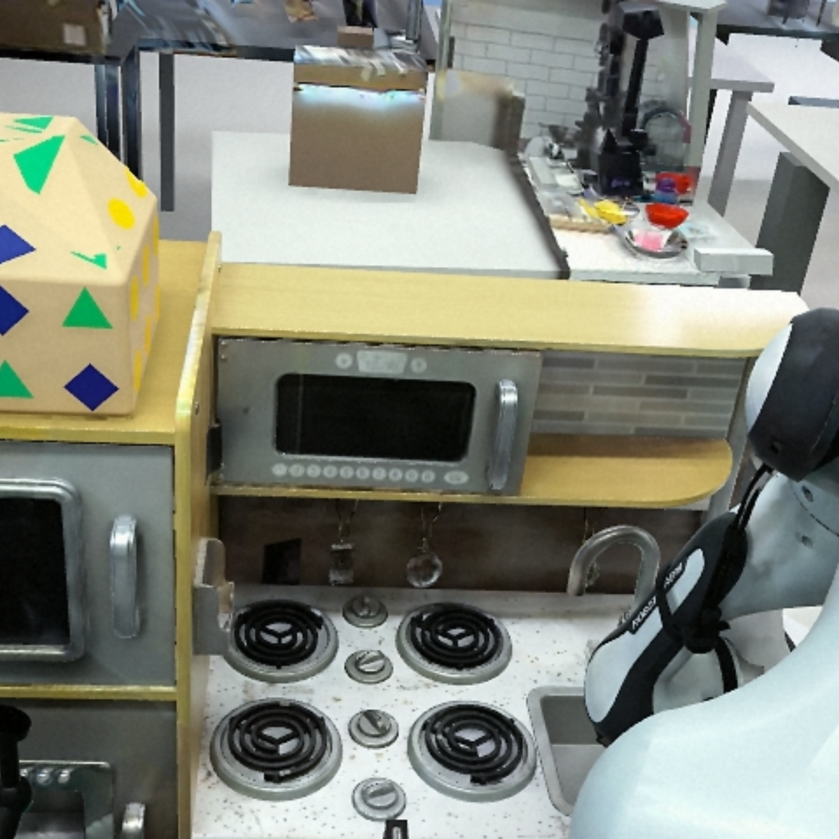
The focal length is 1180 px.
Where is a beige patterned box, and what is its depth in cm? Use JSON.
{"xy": [51, 301], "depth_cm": 83.4}
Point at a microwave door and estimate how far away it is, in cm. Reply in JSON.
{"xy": [284, 381], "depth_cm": 113.3}
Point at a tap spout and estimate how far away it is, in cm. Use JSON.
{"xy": [581, 560], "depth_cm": 125.3}
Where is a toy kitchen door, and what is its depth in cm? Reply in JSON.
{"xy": [18, 546], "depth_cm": 92.6}
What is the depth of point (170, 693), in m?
1.008
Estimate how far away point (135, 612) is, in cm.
93.1
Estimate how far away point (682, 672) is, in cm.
94.6
